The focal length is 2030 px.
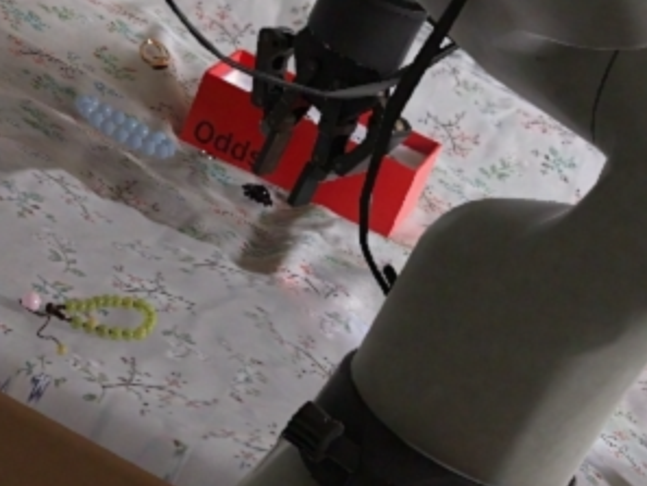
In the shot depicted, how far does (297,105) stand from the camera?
1468mm

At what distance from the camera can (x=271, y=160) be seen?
1.497 metres

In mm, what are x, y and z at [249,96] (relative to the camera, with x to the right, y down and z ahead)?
(-56, -110, 1536)

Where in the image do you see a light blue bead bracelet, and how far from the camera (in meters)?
(155, 142), 1.498 meters

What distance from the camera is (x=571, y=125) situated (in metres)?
0.833

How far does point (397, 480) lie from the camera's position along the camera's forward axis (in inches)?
33.03

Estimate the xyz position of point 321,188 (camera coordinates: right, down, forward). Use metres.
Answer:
(-0.002, -0.041, 1.541)

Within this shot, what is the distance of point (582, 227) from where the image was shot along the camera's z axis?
0.807m

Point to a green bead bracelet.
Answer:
(79, 306)

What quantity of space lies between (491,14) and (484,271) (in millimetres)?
113

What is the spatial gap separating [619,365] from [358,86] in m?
0.621

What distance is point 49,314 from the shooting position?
116.8cm

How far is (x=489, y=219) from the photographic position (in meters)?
0.851

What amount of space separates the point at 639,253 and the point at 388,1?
0.622 m

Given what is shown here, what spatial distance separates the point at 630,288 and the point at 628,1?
16.9cm

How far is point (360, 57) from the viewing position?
4.619ft
